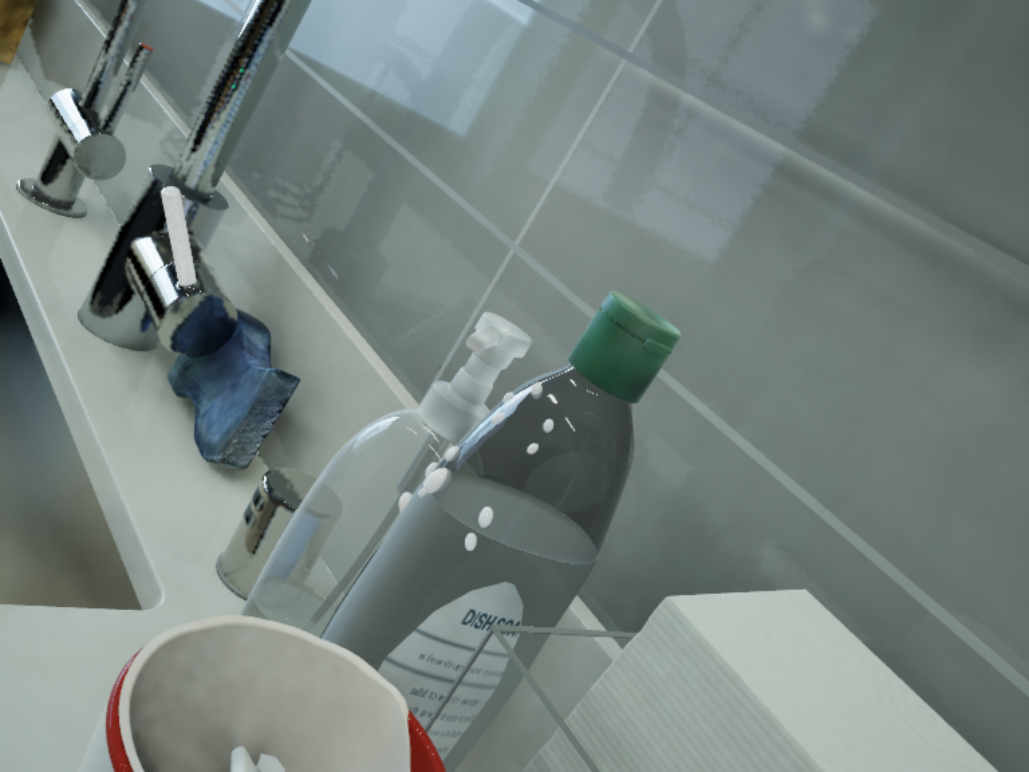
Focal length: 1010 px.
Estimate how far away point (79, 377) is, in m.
0.590
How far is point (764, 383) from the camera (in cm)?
40.0
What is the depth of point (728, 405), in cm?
41.0
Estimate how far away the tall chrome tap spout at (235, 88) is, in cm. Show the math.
Physical size ≈ 2.7 cm
Opposite edges: (217, 79), (259, 101)
Size in the image = sqrt((259 - 217)^2 + (101 - 79)^2) = 47 px
Depth = focal length * physical size / size in the image = 1010 * 2.7 / 47 = 58.0 cm
